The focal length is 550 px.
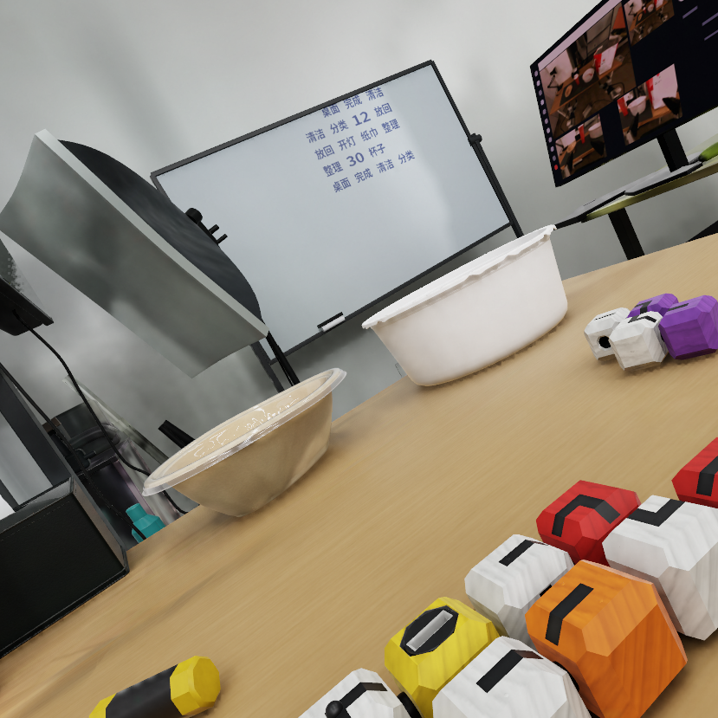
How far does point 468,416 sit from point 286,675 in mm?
245

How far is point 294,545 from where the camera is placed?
1.190ft

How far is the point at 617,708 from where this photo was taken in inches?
4.72

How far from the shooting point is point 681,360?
12.13 inches

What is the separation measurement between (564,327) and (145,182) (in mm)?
1501

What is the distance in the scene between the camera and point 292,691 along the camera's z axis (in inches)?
8.41

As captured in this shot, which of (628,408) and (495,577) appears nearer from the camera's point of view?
(495,577)

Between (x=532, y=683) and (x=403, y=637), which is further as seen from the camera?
(x=403, y=637)

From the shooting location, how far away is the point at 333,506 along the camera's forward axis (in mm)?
394

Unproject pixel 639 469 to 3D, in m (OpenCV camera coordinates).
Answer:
(0.121, 0.048, 0.225)

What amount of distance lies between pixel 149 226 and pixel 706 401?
1.523m

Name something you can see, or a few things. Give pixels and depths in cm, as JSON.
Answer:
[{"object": "purple white blocks", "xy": [675, 333], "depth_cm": 29.8}, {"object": "orange white blocks", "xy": [586, 643], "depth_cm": 11.9}, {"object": "black tissue box", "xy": [19, 598], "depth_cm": 48.3}, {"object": "white round bowl", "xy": [528, 300], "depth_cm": 52.0}]

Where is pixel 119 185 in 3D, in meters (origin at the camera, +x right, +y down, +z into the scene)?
(-0.622, -0.451, 1.563)

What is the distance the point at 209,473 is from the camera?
1.497ft

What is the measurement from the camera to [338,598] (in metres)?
0.263

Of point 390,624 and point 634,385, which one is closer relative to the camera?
point 390,624

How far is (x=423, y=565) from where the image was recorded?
0.249 m

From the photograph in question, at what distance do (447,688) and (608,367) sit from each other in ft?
0.940
